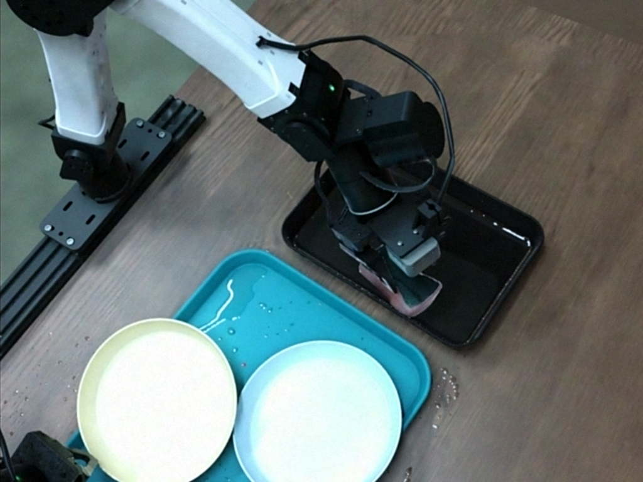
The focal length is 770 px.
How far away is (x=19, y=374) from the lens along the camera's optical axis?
922 mm

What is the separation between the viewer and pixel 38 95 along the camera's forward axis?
6.922 feet

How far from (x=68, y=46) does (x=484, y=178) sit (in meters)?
0.522

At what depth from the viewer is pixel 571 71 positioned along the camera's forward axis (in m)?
1.034

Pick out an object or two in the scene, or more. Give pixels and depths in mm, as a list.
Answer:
- pale yellow plate (149, 371): 863 mm

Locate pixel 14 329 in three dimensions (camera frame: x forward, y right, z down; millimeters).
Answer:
(929, -372, 107)

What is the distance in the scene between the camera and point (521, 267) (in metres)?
0.894

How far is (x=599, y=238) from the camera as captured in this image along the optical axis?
3.004ft

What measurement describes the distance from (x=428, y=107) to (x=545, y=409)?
0.351 metres

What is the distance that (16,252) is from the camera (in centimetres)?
188.0

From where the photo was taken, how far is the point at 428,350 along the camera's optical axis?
0.876 metres

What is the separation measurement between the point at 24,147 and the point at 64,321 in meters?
1.228

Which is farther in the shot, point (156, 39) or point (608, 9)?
point (156, 39)

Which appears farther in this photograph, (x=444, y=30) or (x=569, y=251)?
(x=444, y=30)

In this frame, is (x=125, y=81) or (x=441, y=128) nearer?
(x=441, y=128)

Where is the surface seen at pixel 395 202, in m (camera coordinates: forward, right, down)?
(0.820, 0.080, -0.041)

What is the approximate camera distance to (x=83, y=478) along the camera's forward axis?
75.0 centimetres

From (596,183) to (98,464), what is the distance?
2.203 ft
